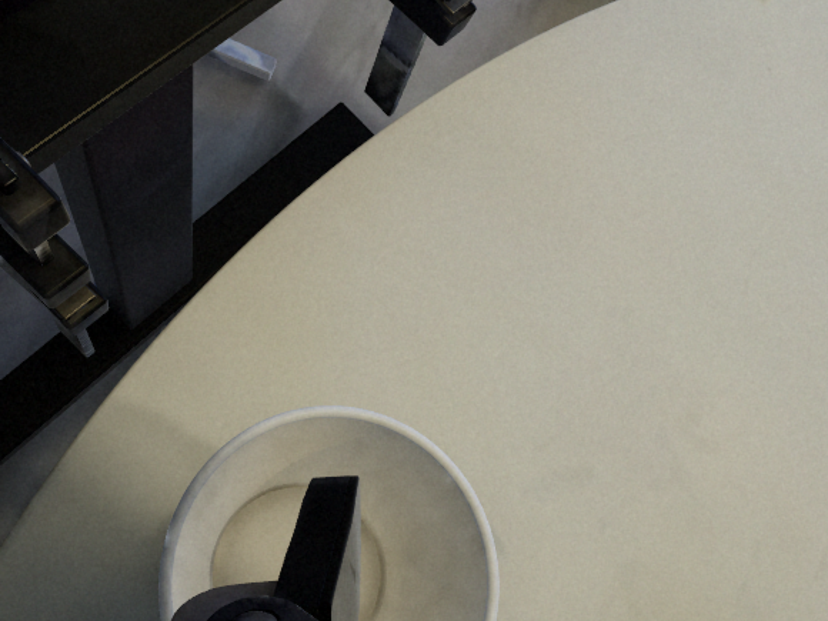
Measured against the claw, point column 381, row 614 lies left.
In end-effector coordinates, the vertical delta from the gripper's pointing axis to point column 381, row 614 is 12.3 cm down.
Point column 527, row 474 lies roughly 24.3 cm from the fingertips.
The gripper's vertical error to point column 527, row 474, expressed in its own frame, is 9.5 cm down.
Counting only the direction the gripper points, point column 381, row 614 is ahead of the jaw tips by 17.4 cm.
